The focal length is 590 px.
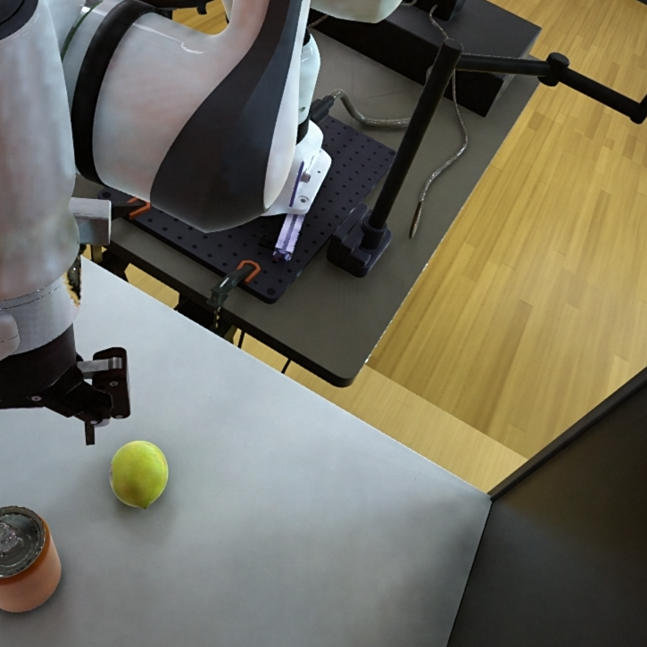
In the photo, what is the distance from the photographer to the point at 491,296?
2.188m

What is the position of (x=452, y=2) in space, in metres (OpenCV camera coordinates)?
(0.280, -0.695, 1.274)

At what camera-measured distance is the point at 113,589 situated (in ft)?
1.720

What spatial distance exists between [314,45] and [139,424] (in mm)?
495

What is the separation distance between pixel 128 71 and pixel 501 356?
188.4 centimetres

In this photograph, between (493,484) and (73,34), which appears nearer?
(73,34)

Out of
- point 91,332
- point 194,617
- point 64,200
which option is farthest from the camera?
point 91,332

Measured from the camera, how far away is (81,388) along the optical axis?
43.8cm

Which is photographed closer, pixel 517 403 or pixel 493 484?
pixel 493 484

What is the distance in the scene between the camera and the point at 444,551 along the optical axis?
0.622 metres

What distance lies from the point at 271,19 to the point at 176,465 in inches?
17.74

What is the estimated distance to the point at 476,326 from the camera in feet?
6.808

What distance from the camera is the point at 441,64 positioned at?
0.673 m

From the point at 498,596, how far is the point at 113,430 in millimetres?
406

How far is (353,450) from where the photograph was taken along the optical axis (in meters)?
0.668

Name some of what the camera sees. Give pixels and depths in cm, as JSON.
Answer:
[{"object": "yellow green lime", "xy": [133, 476], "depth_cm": 53.9}]

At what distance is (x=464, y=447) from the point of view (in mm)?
1755

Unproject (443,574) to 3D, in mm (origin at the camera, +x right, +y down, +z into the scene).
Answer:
(125, 259, 606)
